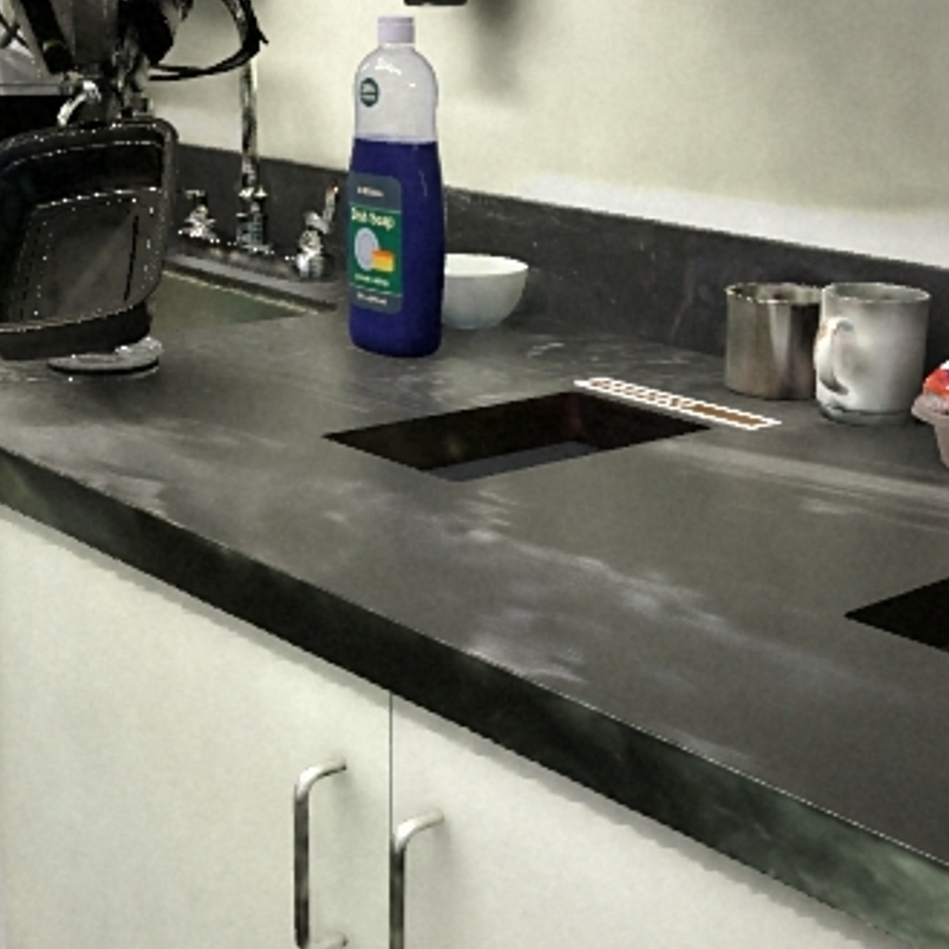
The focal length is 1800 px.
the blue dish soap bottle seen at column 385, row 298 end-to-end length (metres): 0.3
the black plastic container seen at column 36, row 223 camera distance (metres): 1.3
